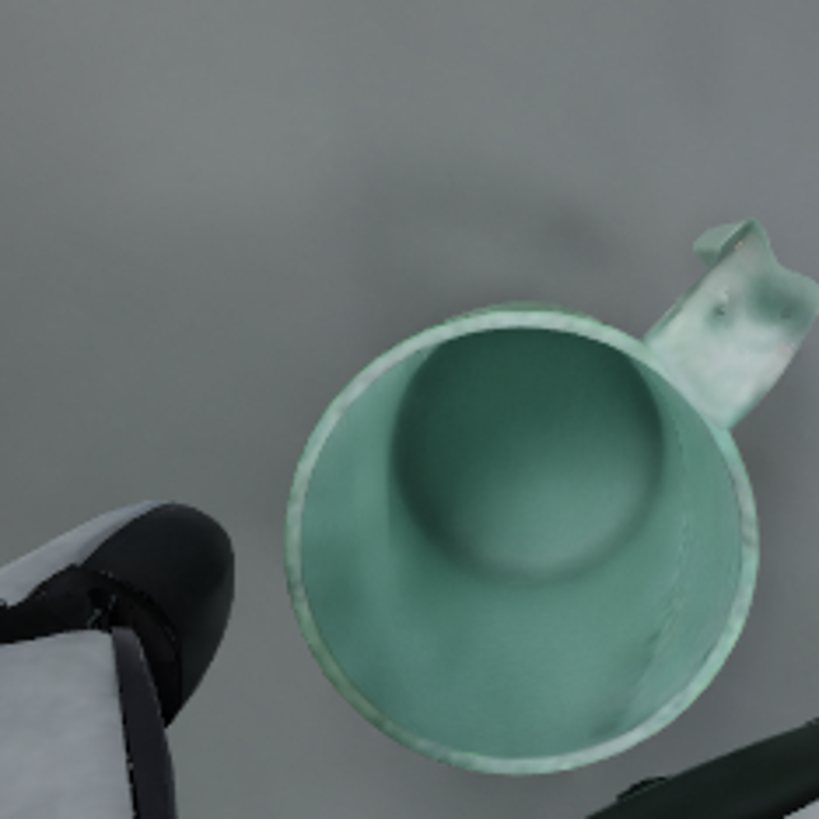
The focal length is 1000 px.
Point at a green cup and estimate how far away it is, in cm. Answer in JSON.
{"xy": [547, 603], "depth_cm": 26.1}
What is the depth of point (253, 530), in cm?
28.5
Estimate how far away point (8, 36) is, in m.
0.272
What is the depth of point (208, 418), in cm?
28.2
